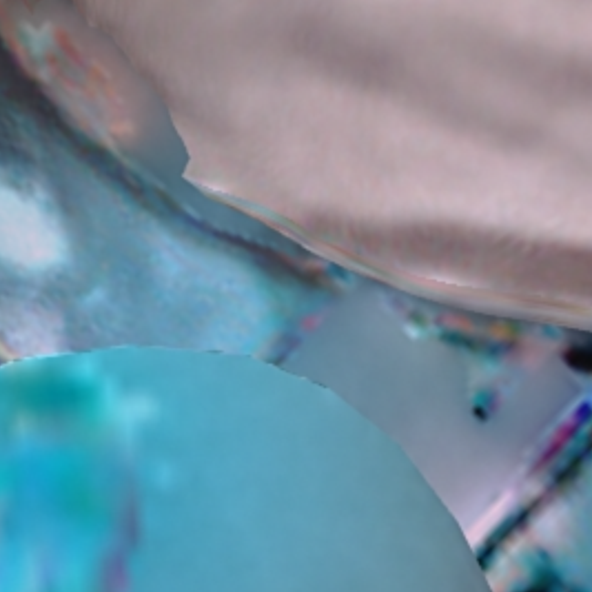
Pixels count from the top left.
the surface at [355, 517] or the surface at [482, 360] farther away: The surface at [482, 360].
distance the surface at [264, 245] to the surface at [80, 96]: 6.0 cm.
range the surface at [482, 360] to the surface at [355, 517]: 17.8 cm.
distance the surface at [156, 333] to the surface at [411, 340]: 5.8 cm.
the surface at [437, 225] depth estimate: 25.2 cm.
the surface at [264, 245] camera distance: 28.0 cm.
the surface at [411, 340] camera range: 26.7 cm.
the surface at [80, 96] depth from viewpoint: 29.9 cm.
